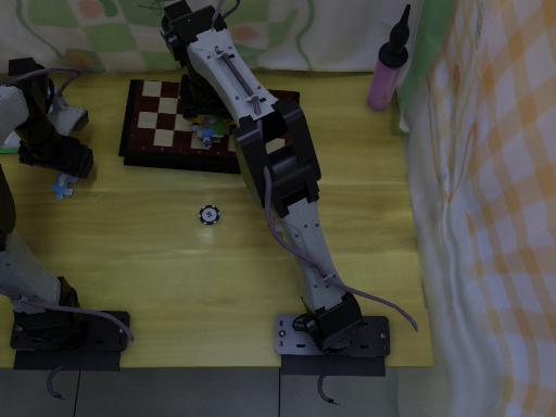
Taking depth into account, what's the distance between the spot at pixel 155,189 and the round chip at pixel 213,216? Tell me briefly.
Roughly 129mm in a straight line.
Using depth, how far is the spot at pixel 308,364 from the spot at pixel 373,253? Tell me briefly.
Looks like 236mm.
What is the direct line distance between the spot at pixel 137,109 and the spot at pixel 91,407? Tell me briefly.
Roughly 986mm in a straight line.
Let me know the depth of the round chip at pixel 213,216. Tell me briefly.
Close to 1060mm.
What distance is the spot at pixel 91,407 from the camera at? Tell me briefly.
The spot at pixel 91,407 sits about 1633mm away.
Distance of the spot at pixel 137,109 from the lens? Tell me briefly.
Maybe 1096mm.
What's the camera's distance to the spot at pixel 308,364? Tell me briefly.
It's 961mm away.
Compute the depth of the spot at pixel 84,242 in camera coordinates. Tell me briefly.
1043mm or so.
